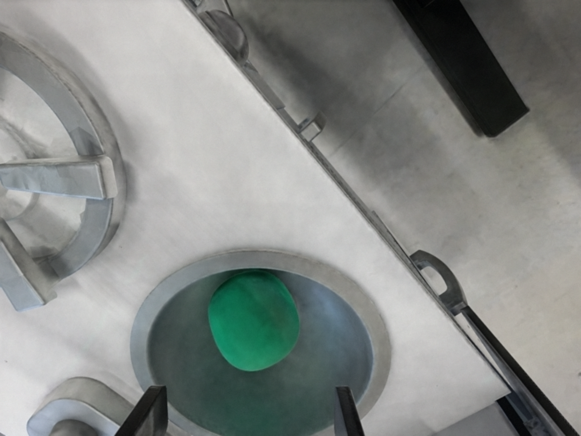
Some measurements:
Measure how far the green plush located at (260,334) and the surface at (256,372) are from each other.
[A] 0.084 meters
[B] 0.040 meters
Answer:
[A]
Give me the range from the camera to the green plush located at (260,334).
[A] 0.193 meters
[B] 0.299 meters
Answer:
[A]
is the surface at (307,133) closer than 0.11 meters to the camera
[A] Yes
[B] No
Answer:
[B]
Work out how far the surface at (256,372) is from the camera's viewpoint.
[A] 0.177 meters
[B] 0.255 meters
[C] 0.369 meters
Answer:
[B]
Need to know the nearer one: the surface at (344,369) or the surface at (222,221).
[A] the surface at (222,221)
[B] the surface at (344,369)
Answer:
[A]
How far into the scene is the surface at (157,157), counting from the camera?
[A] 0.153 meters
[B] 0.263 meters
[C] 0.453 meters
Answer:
[A]
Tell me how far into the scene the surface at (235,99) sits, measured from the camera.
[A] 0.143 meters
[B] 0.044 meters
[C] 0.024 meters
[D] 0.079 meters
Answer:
[A]
